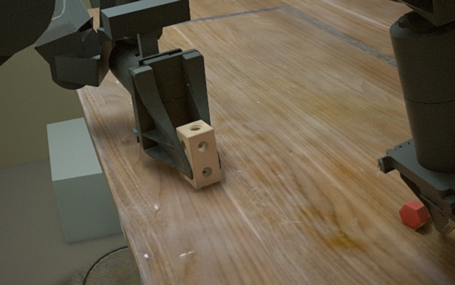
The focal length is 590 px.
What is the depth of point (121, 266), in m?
1.890
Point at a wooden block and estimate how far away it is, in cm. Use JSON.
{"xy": [193, 135], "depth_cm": 58.8}
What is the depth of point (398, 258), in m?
0.498
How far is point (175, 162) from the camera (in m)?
0.629
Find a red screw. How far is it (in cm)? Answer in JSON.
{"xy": [416, 214], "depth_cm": 52.2}
